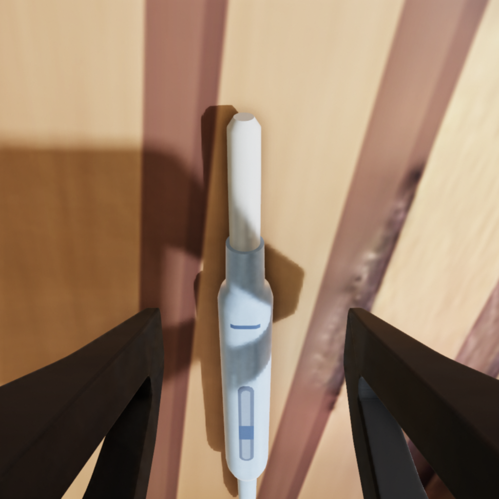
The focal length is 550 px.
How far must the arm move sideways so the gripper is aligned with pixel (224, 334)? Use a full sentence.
Centering the tool tip on pixel (224, 334) calls for a sideways translation of 6 millimetres left.
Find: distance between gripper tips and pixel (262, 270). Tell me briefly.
Pixel (262, 270) lies roughly 13 millimetres from the fingertips.
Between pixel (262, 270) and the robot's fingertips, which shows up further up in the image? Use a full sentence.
In the image, pixel (262, 270) appears further up.
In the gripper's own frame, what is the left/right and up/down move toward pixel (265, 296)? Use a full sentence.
In the wrist camera view, aligning the jaws with pixel (265, 296) takes a move of 3 millimetres right and 6 millimetres up.
